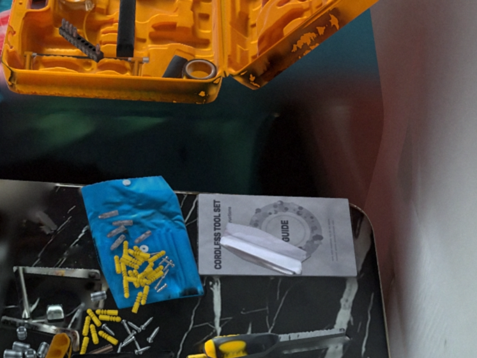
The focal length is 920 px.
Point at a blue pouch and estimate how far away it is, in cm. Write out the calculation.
Location: (151, 199)
Edge pixels: (96, 252), (186, 229)
Apparent size = √((186 − 96)² + (252 − 229)²) = 93 px
Real size ≈ 10.7 cm
Distance = focal length × real size / apparent size = 920 × 10.7 / 93 = 105.8 cm
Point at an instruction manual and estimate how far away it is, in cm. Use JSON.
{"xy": [324, 243], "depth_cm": 106.5}
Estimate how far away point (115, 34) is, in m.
1.257
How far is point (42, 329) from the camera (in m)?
0.959
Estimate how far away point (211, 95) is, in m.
1.196
